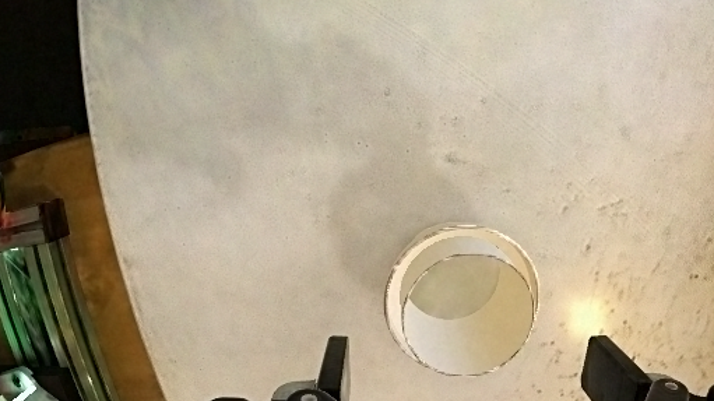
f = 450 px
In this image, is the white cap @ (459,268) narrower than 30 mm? No.
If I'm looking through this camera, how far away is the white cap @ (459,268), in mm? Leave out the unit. 249
